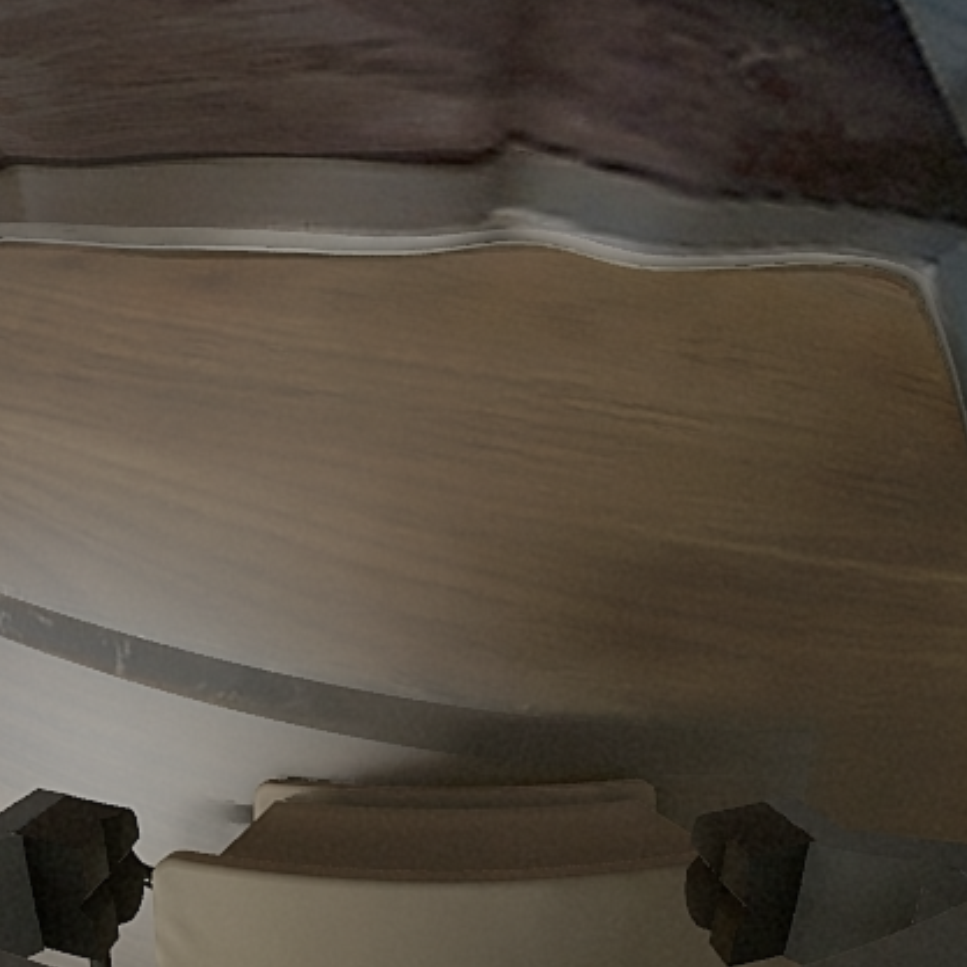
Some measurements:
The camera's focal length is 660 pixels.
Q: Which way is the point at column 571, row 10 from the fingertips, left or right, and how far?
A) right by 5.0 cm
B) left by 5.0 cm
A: A
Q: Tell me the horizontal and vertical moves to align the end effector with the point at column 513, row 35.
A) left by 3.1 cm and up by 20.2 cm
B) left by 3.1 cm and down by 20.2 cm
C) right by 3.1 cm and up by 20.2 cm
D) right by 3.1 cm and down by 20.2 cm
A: C
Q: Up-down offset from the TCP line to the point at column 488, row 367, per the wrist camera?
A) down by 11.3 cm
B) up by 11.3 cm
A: B
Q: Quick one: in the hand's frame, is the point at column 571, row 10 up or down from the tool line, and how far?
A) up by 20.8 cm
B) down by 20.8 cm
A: A
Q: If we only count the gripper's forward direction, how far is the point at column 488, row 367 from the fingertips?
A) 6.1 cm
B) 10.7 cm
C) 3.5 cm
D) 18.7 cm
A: D
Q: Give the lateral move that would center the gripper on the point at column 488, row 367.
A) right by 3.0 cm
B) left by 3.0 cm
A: A
